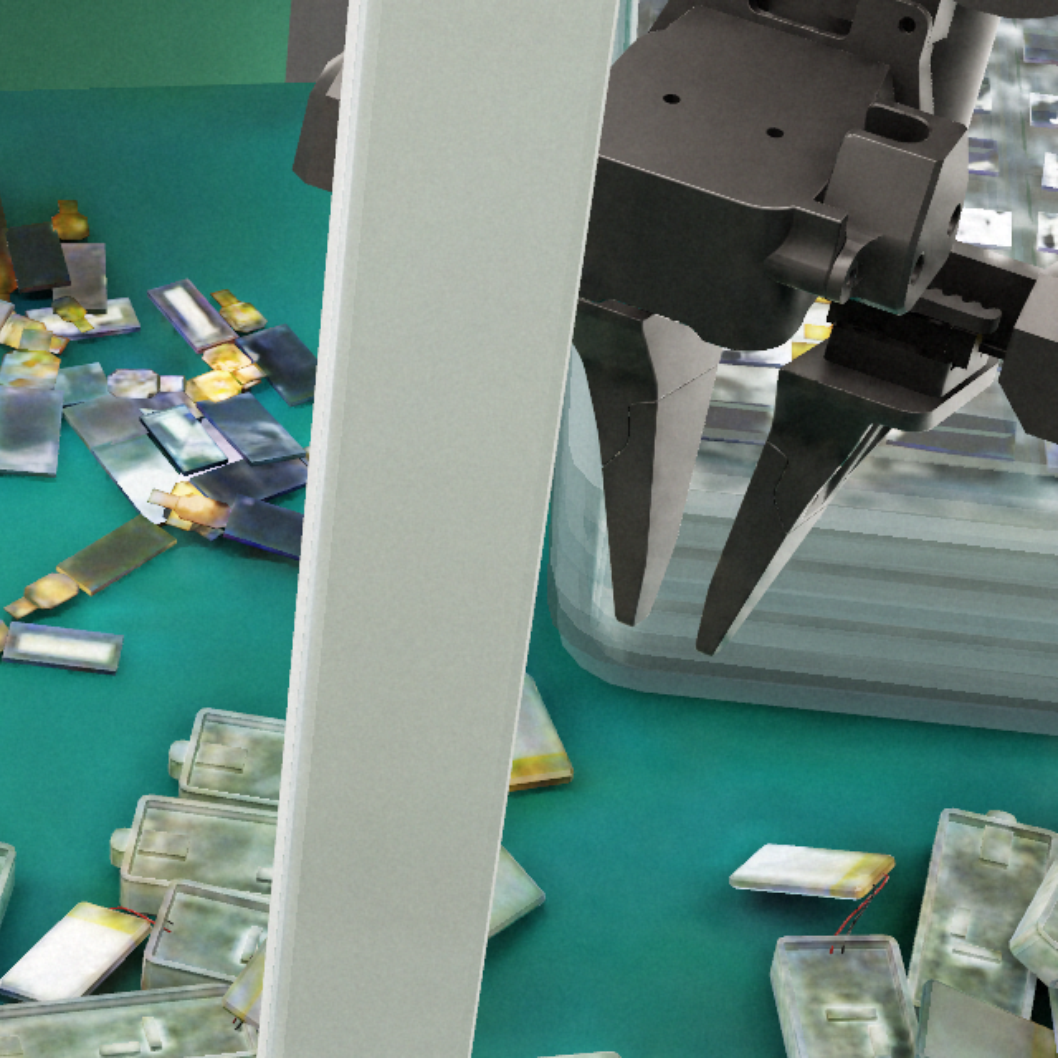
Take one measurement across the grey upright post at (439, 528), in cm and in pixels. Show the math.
Actual size ≈ 4.0 cm
Edge pixels: (304, 517), (543, 538)
Apparent size = √((543 − 304)² + (538 − 517)²) = 240 px
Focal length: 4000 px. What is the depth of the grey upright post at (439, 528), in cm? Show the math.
Distance = focal length × actual size ÷ apparent size = 4000 × 4.0 ÷ 240 = 66.7 cm
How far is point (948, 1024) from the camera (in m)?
0.802
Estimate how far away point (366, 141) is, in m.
0.597
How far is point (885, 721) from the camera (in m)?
0.893
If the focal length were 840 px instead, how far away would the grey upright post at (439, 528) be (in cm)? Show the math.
Distance = focal length × actual size ÷ apparent size = 840 × 4.0 ÷ 240 = 14.0 cm
